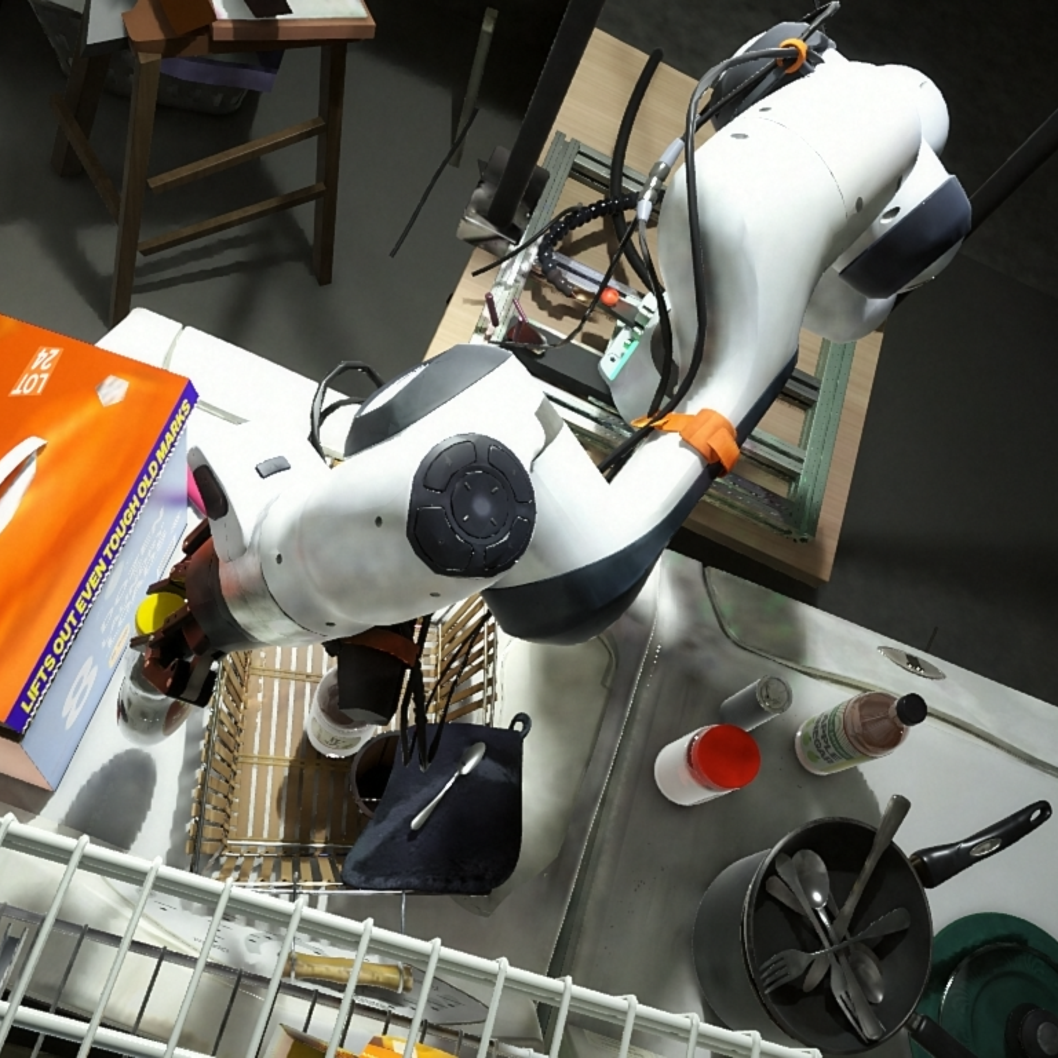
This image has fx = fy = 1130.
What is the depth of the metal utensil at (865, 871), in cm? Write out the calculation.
Real size ≈ 14.4 cm
Edges: (834, 934), (903, 796)
Size in the image = √((903 − 834)² + (934 − 796)²) = 154 px
Distance = focal length × real size ÷ size in the image = 1130 × 14.4 ÷ 154 = 105.7 cm
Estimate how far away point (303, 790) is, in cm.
107.2
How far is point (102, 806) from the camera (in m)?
1.020
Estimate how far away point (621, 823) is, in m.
1.160
